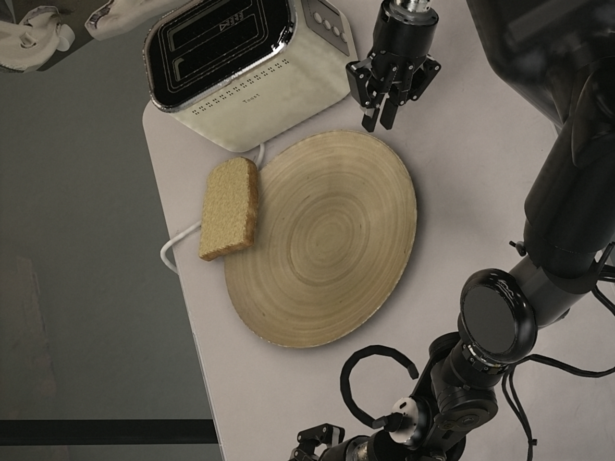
Q: Between point <179, 403> and point <540, 241>, which is nearer the lens? Reply in plain English.
A: Point <540, 241>, I think.
Q: Between point <429, 379> and the beige round plate @ <351, 186>, which is nearer the lens? Reply in plain English.
A: Point <429, 379>, I think.
Q: Between point <461, 347> and point <191, 270>, which is nearer the lens? Reply in plain English.
A: Point <461, 347>, I think.
Q: Tell me how far into the scene the bread @ <231, 200> sits, measured from the camera. Reply in plain English.
A: It's about 2.68 m away.
Q: distance the bread @ <231, 200> and the beige round plate @ <351, 186>
Reply in plain English.
A: Estimated: 0.18 m.
Q: Determine the distance from point <145, 59> to point <179, 403>. Reply in plain English.
A: It's about 1.11 m.
